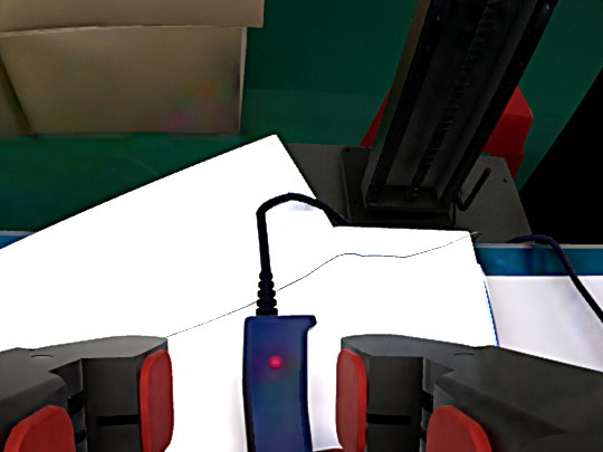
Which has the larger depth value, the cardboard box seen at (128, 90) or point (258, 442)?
cardboard box seen at (128, 90)

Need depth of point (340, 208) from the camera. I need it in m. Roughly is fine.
0.75

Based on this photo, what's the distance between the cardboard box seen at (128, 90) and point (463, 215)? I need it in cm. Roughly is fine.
94

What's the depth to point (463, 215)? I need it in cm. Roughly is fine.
77

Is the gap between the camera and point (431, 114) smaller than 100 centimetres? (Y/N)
Y

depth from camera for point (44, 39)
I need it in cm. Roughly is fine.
103

